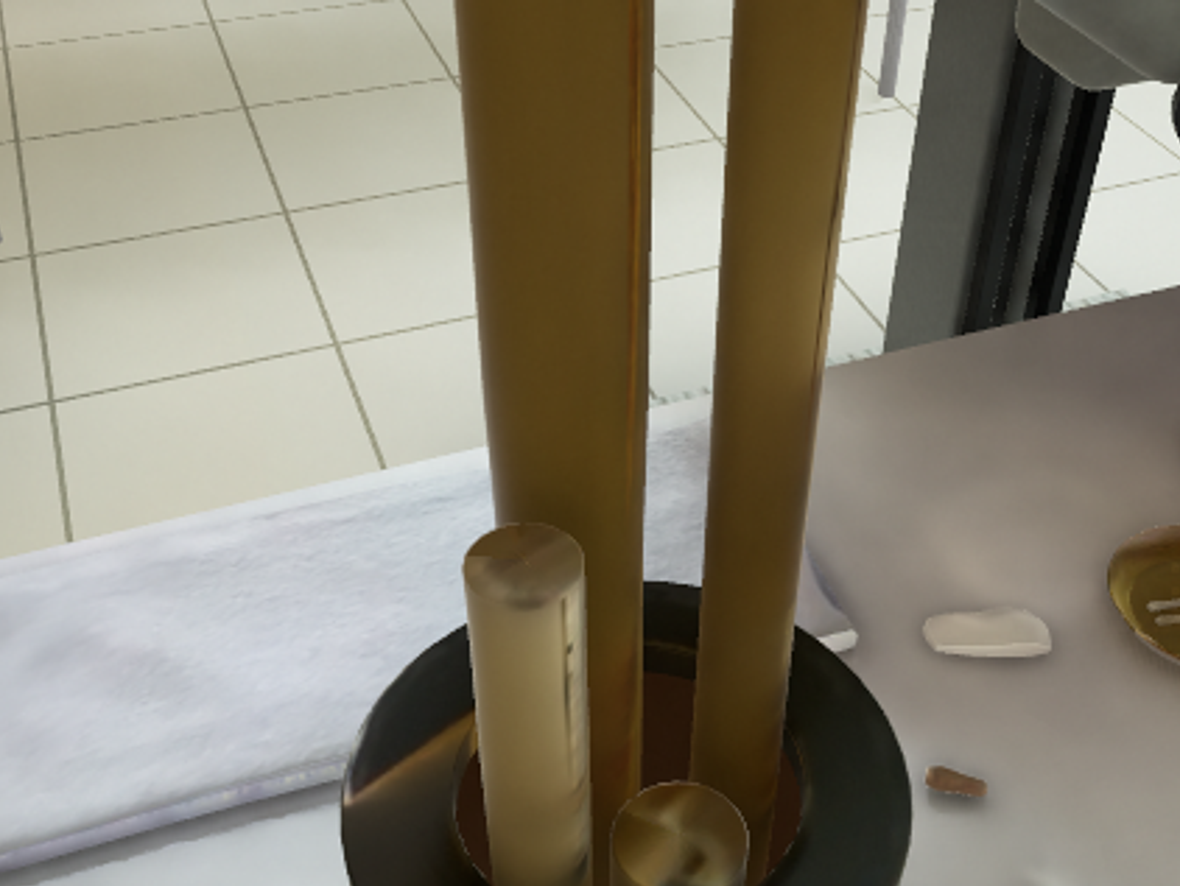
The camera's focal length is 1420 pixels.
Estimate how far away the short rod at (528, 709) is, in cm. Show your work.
Physical span ≈ 2.5 cm
Opposite edges: (475, 711), (586, 707)
Apparent span = √((586 - 475)² + (711 - 707)²) = 111 px
Depth = focal length × physical span / apparent span = 1420 × 2.5 / 111 = 32.0 cm
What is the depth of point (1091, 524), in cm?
69.0
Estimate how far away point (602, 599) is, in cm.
34.6
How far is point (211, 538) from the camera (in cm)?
64.5
